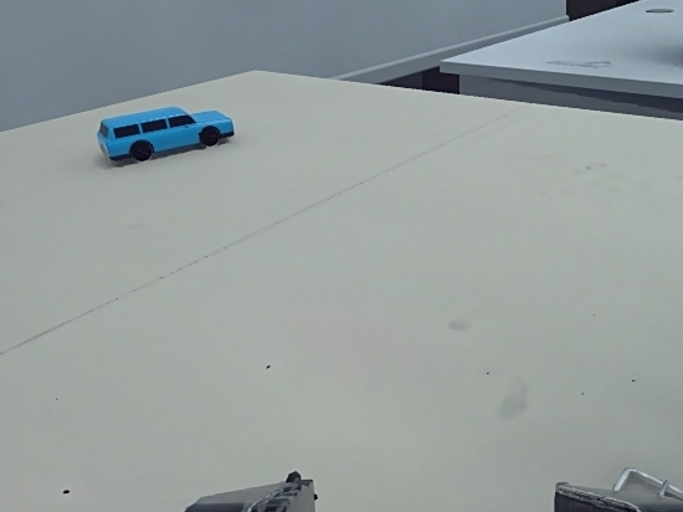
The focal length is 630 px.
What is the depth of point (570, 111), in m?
0.566
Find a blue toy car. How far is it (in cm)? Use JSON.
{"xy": [119, 143], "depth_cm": 48.6}
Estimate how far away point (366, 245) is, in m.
0.346
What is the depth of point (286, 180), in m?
0.444
